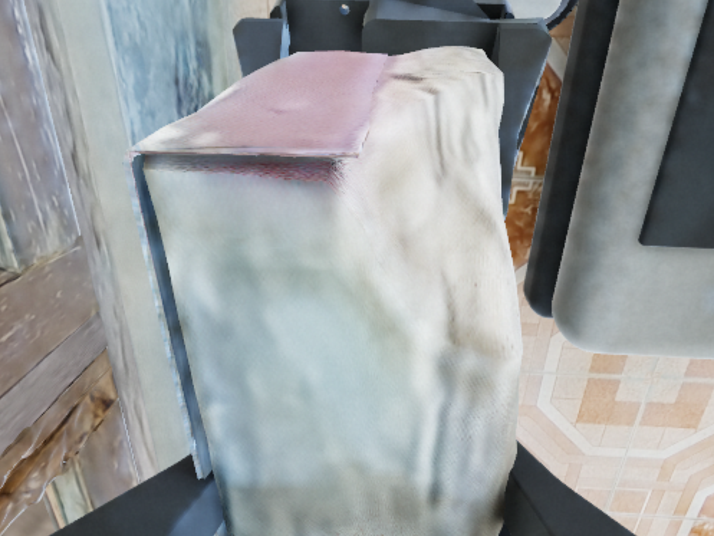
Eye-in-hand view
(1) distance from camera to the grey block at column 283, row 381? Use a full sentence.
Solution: Looking through the camera, the grey block at column 283, row 381 is about 59 mm away.
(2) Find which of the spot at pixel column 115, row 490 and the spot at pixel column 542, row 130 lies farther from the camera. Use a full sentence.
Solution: Comparing the spot at pixel column 542, row 130 and the spot at pixel column 115, row 490, the more distant object is the spot at pixel column 542, row 130.
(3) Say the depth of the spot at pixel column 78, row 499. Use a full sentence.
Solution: The distance from the camera to the spot at pixel column 78, row 499 is 379 mm.
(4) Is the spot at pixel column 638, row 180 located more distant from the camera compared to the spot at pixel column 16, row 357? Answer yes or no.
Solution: Yes
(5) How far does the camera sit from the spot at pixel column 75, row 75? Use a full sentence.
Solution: Relative to the camera, the spot at pixel column 75, row 75 sits at a depth of 328 mm.
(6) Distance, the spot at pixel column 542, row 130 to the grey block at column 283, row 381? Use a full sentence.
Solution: The straight-line distance between the spot at pixel column 542, row 130 and the grey block at column 283, row 381 is 571 mm.
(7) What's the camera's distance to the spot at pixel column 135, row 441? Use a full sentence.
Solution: In this image, the depth of the spot at pixel column 135, row 441 is roughly 457 mm.
